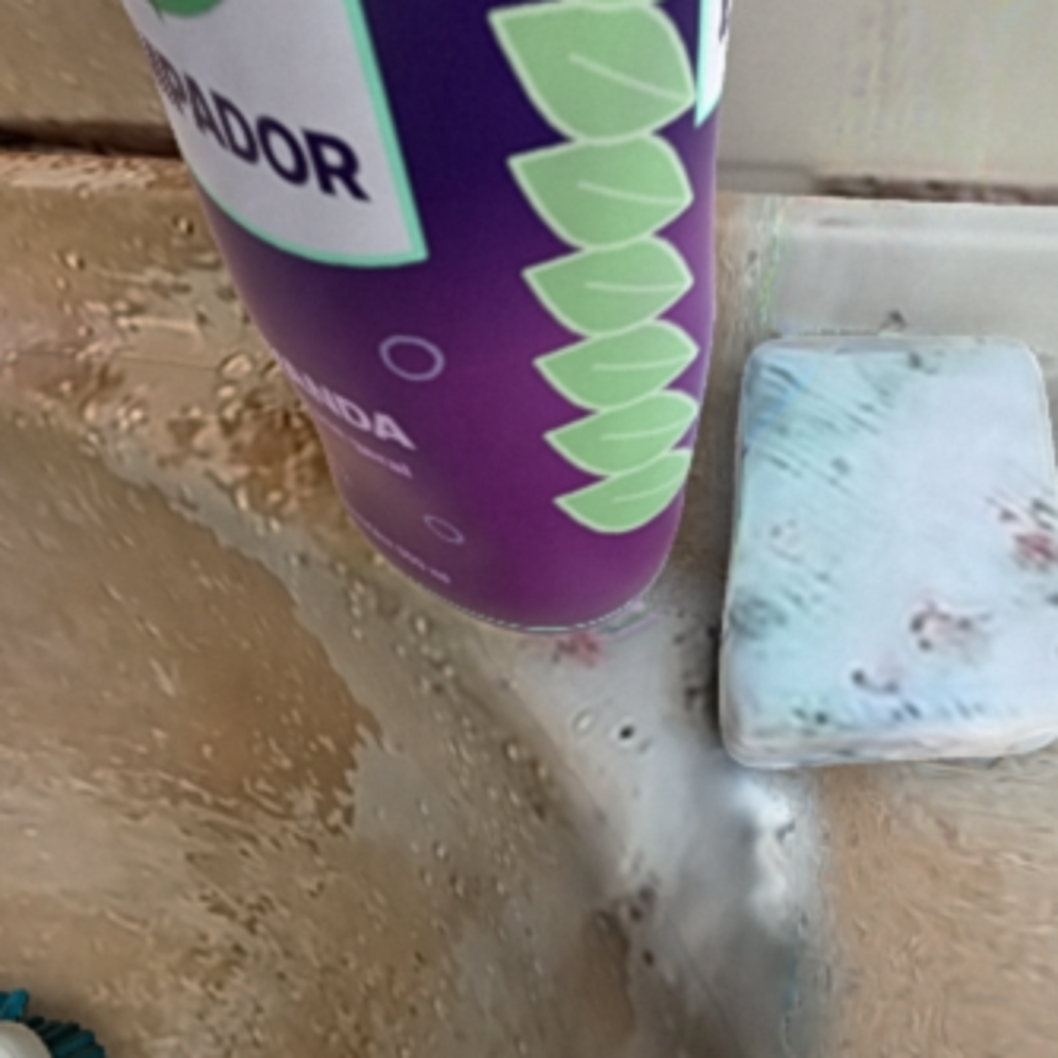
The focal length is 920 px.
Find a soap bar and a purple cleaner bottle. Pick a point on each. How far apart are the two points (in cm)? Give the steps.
Soap bar: at (847, 492), depth ≈ 15.5 cm
Purple cleaner bottle: at (375, 131), depth ≈ 7.7 cm
Offset across the image ≈ 6.3 cm
Depth offset = 15.5 - 7.7 = 7.8 cm
Distance = √(offset across the image² + depth offset²) = √(6.3² + 7.8²) = 10.0 cm
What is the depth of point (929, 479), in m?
0.157
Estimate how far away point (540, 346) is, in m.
0.102
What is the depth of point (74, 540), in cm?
22.6
